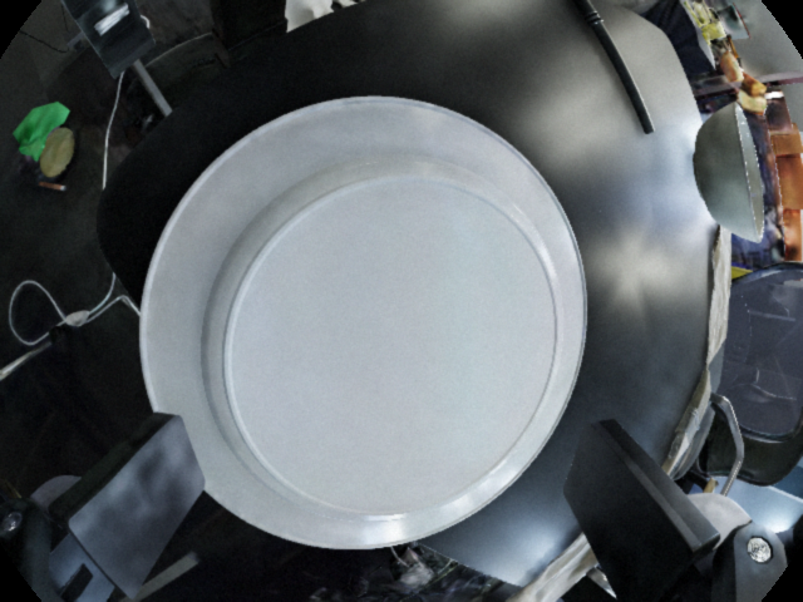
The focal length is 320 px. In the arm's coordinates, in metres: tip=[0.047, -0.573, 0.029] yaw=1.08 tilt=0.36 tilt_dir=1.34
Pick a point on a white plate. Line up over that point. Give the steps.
White plate: at (326, 292)
Where the gripper would land: (353, 390)
Error right in the image ≈ -0.006 m
Error up in the image ≈ 0.031 m
Image right, in the arm's axes = (cos(yaw), sin(yaw)) = (cos(1.08), sin(1.08)) = (0.471, 0.882)
Image up, in the arm's axes = (-sin(yaw), cos(yaw)) = (-0.882, 0.471)
Move = error right × image right + error up × image up = -0.006 × (0.471, 0.882) + 0.031 × (-0.882, 0.471) = (-0.030, 0.009) m
New position = tip + move = (0.047, -0.573) + (-0.030, 0.009) = (0.017, -0.564) m
Distance to move = √((-0.030)² + 0.009²) = 0.031 m
Already lined up (within 0.02 m)? 0.031 ≥ 0.02, so no
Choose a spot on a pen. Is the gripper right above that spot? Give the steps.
Pen: at (614, 50)
Where the gripper would land: (353, 390)
Error right in the image ≈ 0.167 m
Error up in the image ≈ 0.186 m
Image right, in the arm's axes = (cos(yaw), sin(yaw)) = (cos(1.08), sin(1.08)) = (0.471, 0.882)
Image up, in the arm's axes = (-sin(yaw), cos(yaw)) = (-0.882, 0.471)
Move = error right × image right + error up × image up = 0.167 × (0.471, 0.882) + 0.186 × (-0.882, 0.471) = (-0.085, 0.235) m
New position = tip + move = (0.047, -0.573) + (-0.085, 0.235) = (-0.038, -0.338) m
Distance to move = √((-0.085)² + 0.235²) = 0.250 m
Lined up (within 0.02 m)? 0.250 ≥ 0.02, so no
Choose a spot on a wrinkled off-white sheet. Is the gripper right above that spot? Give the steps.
Wrinkled off-white sheet: at (718, 326)
Where the gripper would land: (353, 390)
Error right in the image ≈ 0.420 m
Error up in the image ≈ -0.024 m, ignoring height (the point only appears above the landing spot because of the viewpoint)
Image right, in the arm's axes = (cos(yaw), sin(yaw)) = (cos(1.08), sin(1.08)) = (0.471, 0.882)
Image up, in the arm's axes = (-sin(yaw), cos(yaw)) = (-0.882, 0.471)
Move = error right × image right + error up × image up = 0.420 × (0.471, 0.882) + (-0.024) × (-0.882, 0.471) = (0.219, 0.359) m
New position = tip + move = (0.047, -0.573) + (0.219, 0.359) = (0.266, -0.214) m
Distance to move = √(0.219² + 0.359²) = 0.421 m
Lined up (within 0.02 m)? 0.421 ≥ 0.02, so no
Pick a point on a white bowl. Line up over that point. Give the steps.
White bowl: at (723, 198)
Where the gripper would land: (353, 390)
Error right in the image ≈ 0.292 m
Error up in the image ≈ 0.103 m
Image right, in the arm's axes = (cos(yaw), sin(yaw)) = (cos(1.08), sin(1.08)) = (0.471, 0.882)
Image up, in the arm's axes = (-sin(yaw), cos(yaw)) = (-0.882, 0.471)
Move = error right × image right + error up × image up = 0.292 × (0.471, 0.882) + 0.103 × (-0.882, 0.471) = (0.047, 0.306) m
New position = tip + move = (0.047, -0.573) + (0.047, 0.306) = (0.094, -0.267) m
Distance to move = √(0.047² + 0.306²) = 0.310 m
Already lined up (within 0.02 m)? 0.310 ≥ 0.02, so no
